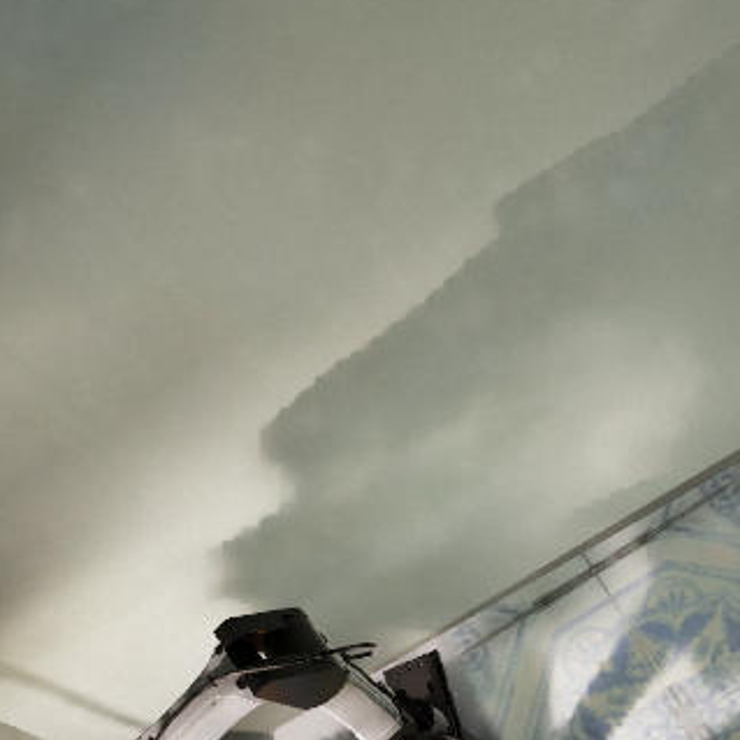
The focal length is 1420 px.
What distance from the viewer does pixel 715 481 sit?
2.33 metres

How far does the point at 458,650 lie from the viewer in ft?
7.74

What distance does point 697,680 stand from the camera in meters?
2.19

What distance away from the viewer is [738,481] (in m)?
2.31

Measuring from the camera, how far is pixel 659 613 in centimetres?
226.1

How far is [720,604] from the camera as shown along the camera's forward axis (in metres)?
2.23
